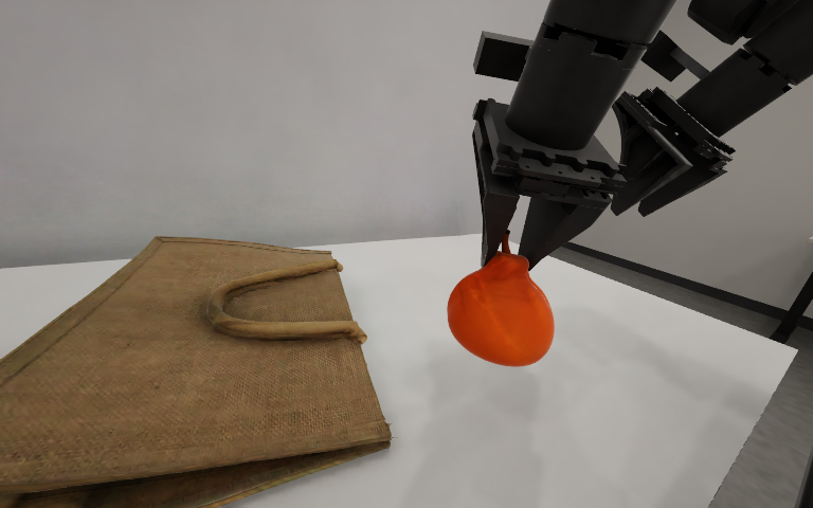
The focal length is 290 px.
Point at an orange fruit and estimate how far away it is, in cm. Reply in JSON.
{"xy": [497, 331], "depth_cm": 20.1}
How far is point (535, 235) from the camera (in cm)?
22.4
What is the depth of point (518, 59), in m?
0.232
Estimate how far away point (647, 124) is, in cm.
29.0
